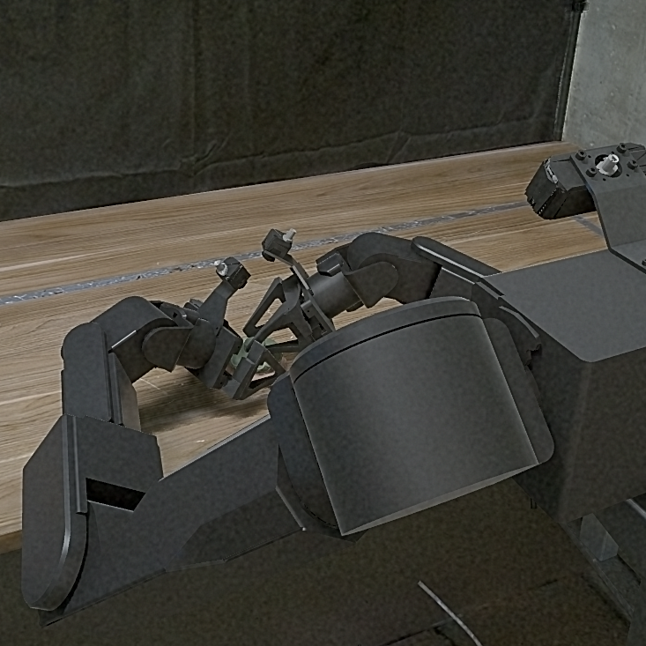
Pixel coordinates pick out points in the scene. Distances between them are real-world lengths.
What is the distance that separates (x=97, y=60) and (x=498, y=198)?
0.712 meters

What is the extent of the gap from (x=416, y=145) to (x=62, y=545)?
121.5cm

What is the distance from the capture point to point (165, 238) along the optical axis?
1462 millimetres

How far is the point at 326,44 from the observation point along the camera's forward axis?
157.0 cm

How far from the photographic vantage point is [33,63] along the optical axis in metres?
1.388

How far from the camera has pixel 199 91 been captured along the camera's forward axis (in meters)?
1.522

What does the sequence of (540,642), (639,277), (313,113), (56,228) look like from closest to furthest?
(639,277), (56,228), (313,113), (540,642)

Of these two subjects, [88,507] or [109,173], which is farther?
[109,173]

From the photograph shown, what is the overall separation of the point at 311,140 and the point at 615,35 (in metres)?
0.623

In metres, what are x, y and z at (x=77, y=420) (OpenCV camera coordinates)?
(-0.216, 0.086, 0.826)

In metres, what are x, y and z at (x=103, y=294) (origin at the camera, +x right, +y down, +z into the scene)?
(-0.306, -0.040, 1.304)

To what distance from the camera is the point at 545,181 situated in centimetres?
62.0

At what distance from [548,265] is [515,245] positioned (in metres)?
0.883

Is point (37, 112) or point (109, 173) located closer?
point (37, 112)

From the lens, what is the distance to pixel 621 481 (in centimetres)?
55.8

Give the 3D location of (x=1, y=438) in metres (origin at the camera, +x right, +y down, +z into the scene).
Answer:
(-0.349, 0.125, 1.027)

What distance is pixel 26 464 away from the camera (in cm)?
85.5

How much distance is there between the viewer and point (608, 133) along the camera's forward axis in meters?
1.788

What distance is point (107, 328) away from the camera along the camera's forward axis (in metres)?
0.969

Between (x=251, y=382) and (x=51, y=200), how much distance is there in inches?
25.36

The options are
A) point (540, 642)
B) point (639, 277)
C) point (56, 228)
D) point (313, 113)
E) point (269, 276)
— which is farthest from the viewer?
point (540, 642)

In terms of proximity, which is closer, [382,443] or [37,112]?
[382,443]

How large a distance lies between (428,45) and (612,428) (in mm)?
1264
